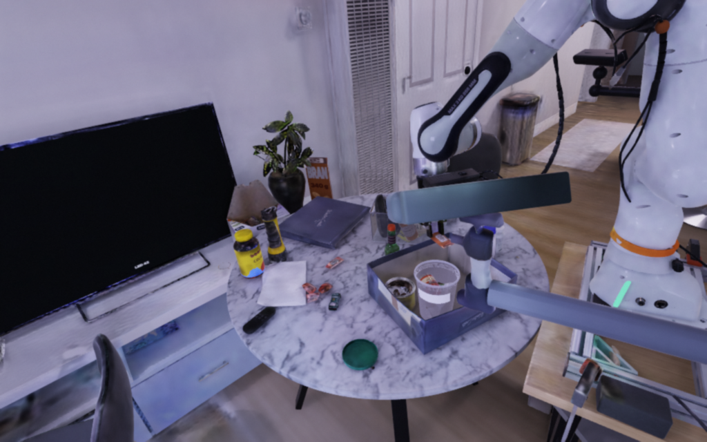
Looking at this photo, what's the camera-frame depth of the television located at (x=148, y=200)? 1.42 m
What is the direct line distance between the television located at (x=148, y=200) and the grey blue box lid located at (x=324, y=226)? 0.69 m
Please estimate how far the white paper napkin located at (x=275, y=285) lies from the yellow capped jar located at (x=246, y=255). 0.13 m
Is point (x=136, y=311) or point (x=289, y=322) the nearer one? Point (x=289, y=322)
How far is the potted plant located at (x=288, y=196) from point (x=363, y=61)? 0.93 m
